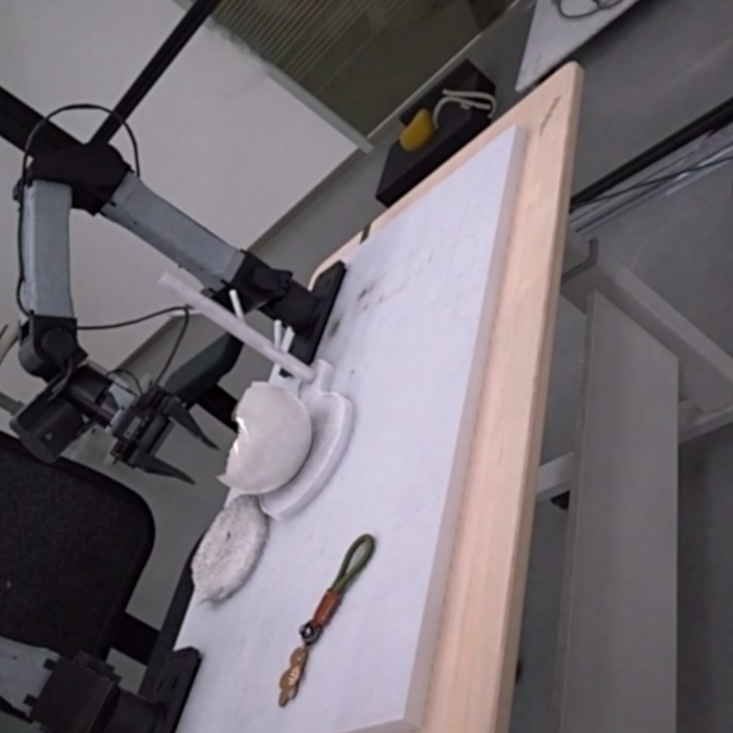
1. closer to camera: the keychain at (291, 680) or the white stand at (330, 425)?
the keychain
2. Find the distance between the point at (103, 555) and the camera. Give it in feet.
approximately 6.2 feet
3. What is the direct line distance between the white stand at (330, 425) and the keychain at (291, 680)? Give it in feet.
approximately 1.1 feet
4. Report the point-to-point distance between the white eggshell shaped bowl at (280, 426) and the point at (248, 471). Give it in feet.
approximately 0.2 feet
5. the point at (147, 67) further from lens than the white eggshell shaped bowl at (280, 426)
yes
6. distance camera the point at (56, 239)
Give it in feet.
approximately 4.1 feet
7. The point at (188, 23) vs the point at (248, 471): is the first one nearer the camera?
no
